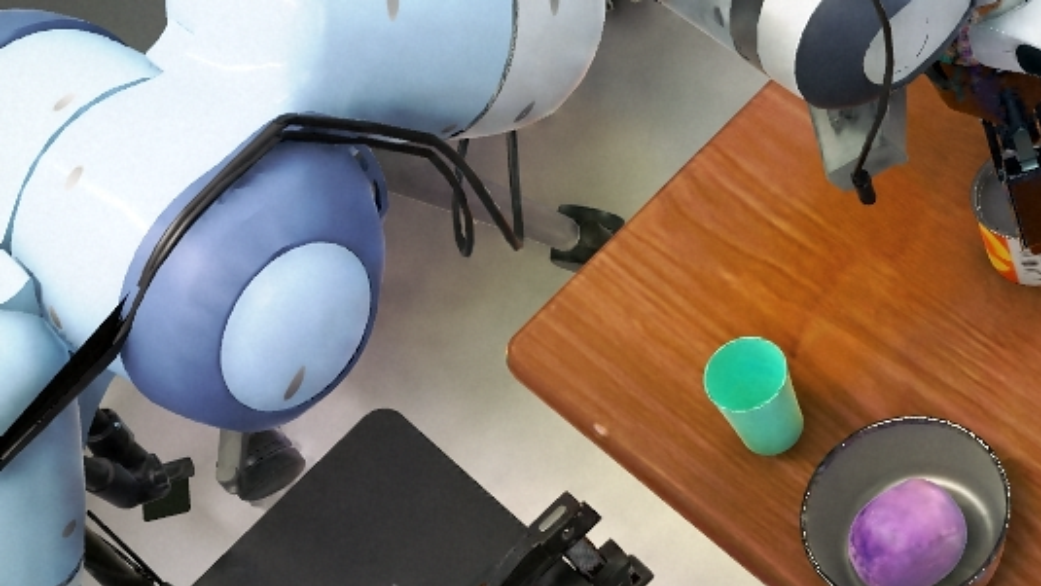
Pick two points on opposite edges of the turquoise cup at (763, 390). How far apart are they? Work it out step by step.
Physical size ≈ 4.4 cm
Opposite edges: (728, 419), (787, 372)
Size in pixels = √((787 - 728)² + (419 - 372)²) = 75 px
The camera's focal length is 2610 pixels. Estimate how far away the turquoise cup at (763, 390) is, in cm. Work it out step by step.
Depth = focal length · physical size / size in pixels = 2610 · 4.4 / 75 = 153.1 cm
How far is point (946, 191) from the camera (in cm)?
159.4
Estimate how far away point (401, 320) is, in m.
2.598
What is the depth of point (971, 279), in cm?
156.1
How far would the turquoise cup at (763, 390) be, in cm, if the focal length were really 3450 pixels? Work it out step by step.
Depth = focal length · physical size / size in pixels = 3450 · 4.4 / 75 = 202.4 cm
